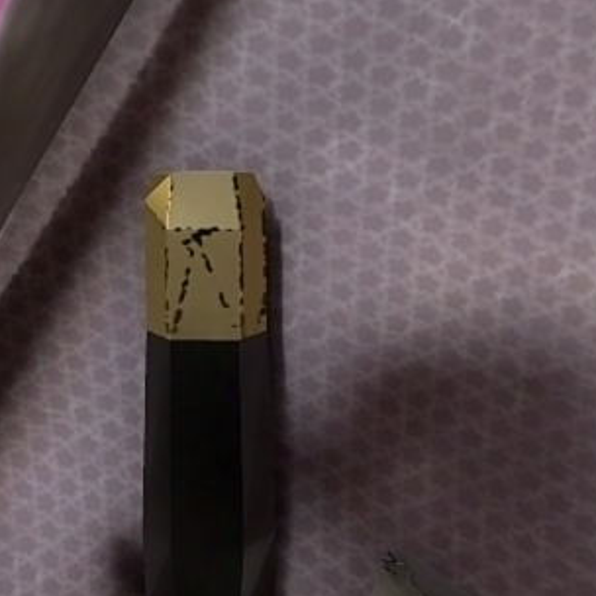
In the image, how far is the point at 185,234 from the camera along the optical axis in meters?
0.113

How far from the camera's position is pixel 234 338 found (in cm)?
11.7

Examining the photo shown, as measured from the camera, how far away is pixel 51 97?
0.104 m

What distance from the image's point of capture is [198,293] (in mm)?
115

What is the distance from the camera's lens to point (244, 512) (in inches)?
4.84

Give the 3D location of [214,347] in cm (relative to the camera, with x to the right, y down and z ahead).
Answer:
(-1.3, 0.8, 11.7)

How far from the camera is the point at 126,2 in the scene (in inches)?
4.23

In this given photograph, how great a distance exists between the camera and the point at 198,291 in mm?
115

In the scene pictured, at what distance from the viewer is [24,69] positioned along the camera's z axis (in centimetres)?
9.0

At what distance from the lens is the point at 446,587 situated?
8.6 centimetres
